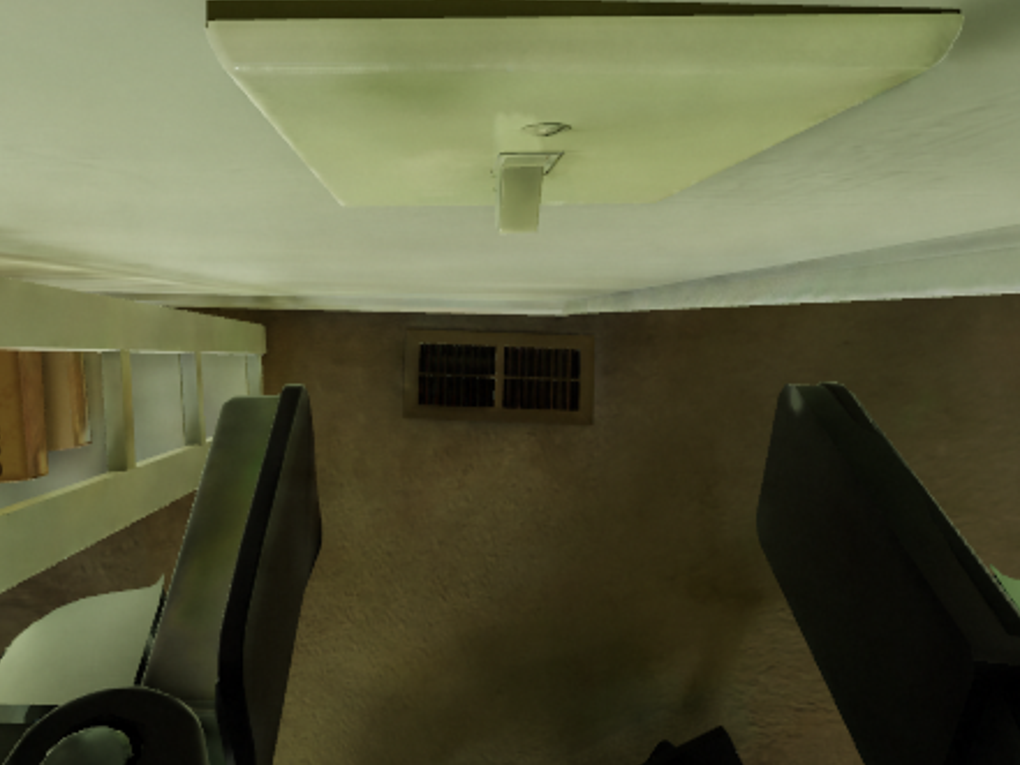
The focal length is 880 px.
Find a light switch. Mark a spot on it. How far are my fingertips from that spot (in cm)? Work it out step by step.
Where the fingertips would meet: at (542, 411), depth ~ 10.1 cm
Light switch: at (750, 82), depth ~ 9.8 cm
Ahead = object depth - fingertip depth = 9.8 - 10.1 = -0.3 cm
Right of the fingertips ~ 2.3 cm
Down from the fingertips ~ -3.7 cm
Distance = sqrt(ahead**2 + right**2 + down**2) = sqrt((-0.3)**2 + 2.3**2 + (-3.7)**2) = 4.4 cm
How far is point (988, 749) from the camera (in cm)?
6.2
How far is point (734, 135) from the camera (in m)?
0.128
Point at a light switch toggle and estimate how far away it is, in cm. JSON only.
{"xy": [519, 216], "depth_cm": 15.7}
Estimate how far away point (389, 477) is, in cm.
131.7
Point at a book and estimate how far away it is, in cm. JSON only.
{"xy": [58, 382], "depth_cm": 70.1}
